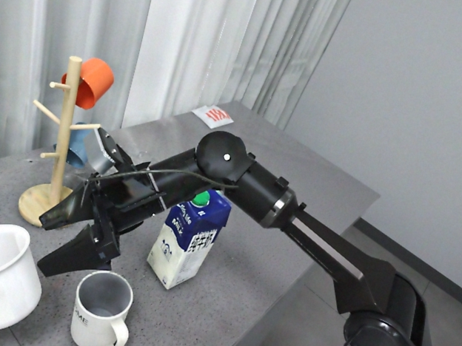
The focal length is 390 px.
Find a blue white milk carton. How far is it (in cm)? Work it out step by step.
Pixel: (183, 256)
Opposite edges: (164, 222), (209, 250)
Span in the image = sqrt((209 - 164)^2 + (250 - 222)^2) = 53 px
Real span: about 10.1 cm
Distance from the camera = focal length * real span / span in the image = 390 * 10.1 / 53 = 74.3 cm
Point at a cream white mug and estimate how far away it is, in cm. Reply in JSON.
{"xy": [98, 307], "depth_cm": 65.8}
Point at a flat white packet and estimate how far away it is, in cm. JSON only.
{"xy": [212, 116], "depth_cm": 134.3}
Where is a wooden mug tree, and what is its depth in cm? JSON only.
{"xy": [32, 200], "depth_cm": 79.5}
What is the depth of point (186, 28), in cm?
112.0
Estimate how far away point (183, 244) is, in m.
0.668
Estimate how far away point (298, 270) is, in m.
0.880
